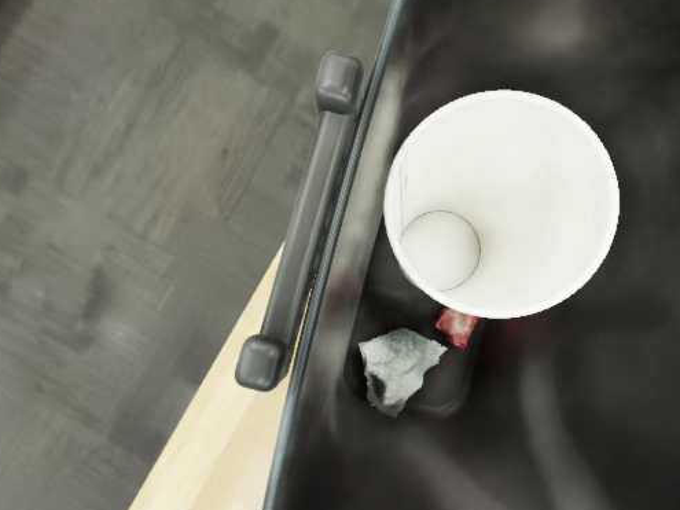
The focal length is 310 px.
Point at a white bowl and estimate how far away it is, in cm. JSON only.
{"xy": [519, 171], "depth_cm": 15.4}
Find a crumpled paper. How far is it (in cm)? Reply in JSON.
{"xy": [404, 366], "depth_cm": 20.4}
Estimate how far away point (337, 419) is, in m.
0.165
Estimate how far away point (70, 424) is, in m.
0.952
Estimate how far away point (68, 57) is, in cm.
97.2
